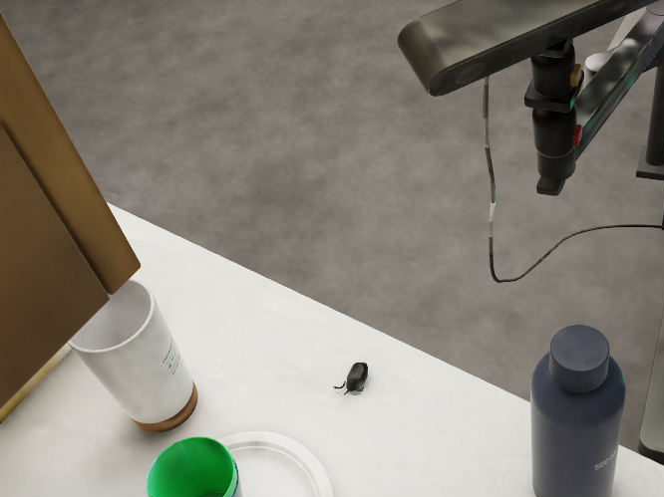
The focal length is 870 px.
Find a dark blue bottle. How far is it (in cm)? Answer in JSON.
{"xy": [562, 416], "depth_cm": 64.7}
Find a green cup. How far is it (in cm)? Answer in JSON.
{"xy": [209, 483], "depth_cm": 81.7}
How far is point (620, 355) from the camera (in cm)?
190.4
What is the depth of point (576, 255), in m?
2.10
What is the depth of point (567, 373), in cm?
62.5
